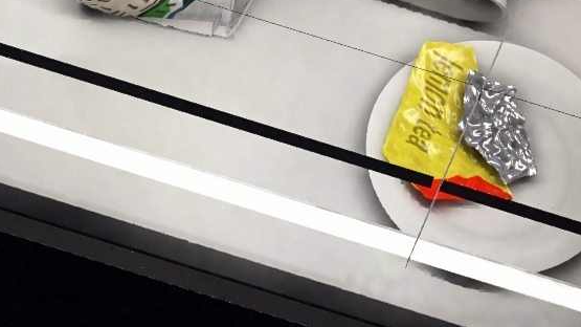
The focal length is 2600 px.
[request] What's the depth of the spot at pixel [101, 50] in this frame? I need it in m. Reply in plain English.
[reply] The depth is 1.54 metres.
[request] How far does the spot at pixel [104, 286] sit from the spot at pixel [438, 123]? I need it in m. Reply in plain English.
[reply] Roughly 0.32 metres in a straight line.
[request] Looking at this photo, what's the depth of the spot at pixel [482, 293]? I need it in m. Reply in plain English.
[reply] Estimated at 1.50 metres.
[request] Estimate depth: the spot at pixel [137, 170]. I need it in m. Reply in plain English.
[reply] Depth: 1.40 metres.
